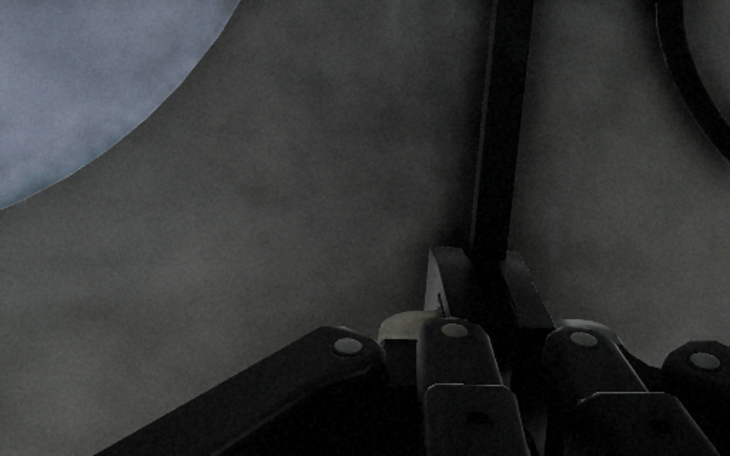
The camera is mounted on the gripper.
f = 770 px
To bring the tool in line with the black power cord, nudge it right.
